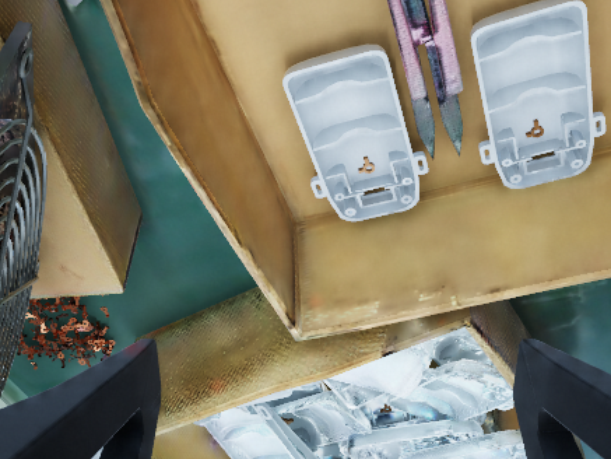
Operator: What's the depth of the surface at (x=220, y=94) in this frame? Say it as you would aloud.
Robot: Two hundred seventy-seven millimetres.
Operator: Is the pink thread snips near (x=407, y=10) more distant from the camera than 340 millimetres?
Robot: No.
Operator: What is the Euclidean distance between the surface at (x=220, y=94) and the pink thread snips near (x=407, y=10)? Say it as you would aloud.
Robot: Eighty millimetres.
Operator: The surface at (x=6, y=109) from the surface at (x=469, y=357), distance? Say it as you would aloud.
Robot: Two hundred ninety-four millimetres.
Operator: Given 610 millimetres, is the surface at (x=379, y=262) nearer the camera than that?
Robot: Yes.
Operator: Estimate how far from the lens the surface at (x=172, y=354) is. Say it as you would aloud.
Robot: Three hundred ninety millimetres.
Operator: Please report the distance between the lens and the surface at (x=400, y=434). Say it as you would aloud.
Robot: Four hundred twenty-seven millimetres.
